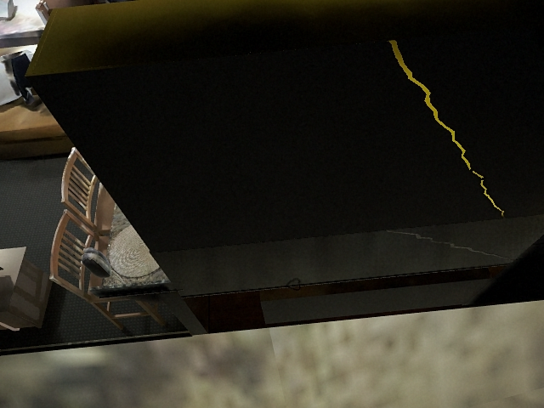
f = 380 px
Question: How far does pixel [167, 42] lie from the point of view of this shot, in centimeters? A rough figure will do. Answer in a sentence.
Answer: The camera is 101 centimeters from pixel [167, 42].

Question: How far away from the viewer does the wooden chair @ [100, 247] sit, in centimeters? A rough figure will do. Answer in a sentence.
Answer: I'd say 271 centimeters.

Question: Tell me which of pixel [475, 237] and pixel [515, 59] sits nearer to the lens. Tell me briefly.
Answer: Pixel [515, 59], I think.

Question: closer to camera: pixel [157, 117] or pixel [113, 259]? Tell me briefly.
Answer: Should be pixel [157, 117].

